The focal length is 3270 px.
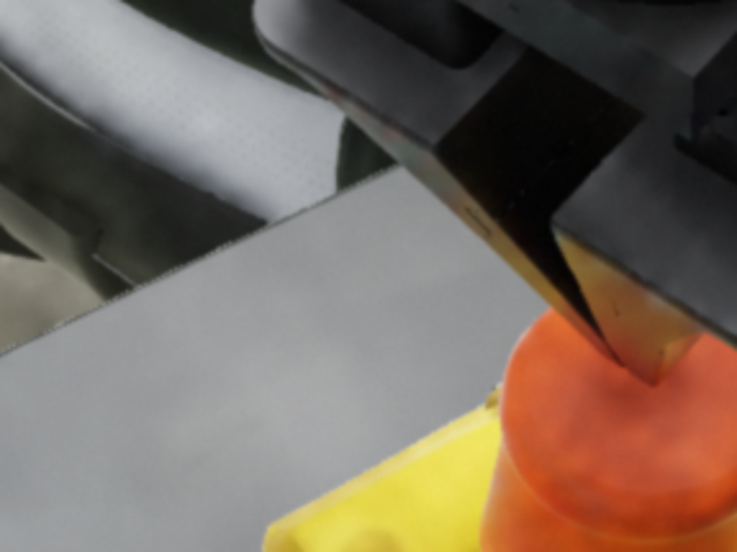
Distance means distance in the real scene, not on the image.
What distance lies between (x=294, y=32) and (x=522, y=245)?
37 millimetres

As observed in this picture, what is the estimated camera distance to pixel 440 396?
1.756 ft

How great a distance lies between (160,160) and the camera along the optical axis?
1.05 metres

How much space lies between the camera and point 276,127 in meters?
1.02

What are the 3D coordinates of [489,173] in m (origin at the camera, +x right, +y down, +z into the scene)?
(0.013, -0.011, 0.356)

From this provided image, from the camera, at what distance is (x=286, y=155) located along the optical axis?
40.22 inches

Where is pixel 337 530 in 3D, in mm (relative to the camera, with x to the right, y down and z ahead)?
(-4, 35, 453)

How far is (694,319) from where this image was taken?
33.3 centimetres

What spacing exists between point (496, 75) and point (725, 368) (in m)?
0.08

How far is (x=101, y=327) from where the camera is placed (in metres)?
0.55

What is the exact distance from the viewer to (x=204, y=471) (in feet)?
1.73

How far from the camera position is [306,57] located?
0.35m

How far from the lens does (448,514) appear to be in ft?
1.49

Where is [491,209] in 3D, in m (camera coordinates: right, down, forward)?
(0.013, -0.007, 0.360)

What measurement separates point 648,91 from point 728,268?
31 mm

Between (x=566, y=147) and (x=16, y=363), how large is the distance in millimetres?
194
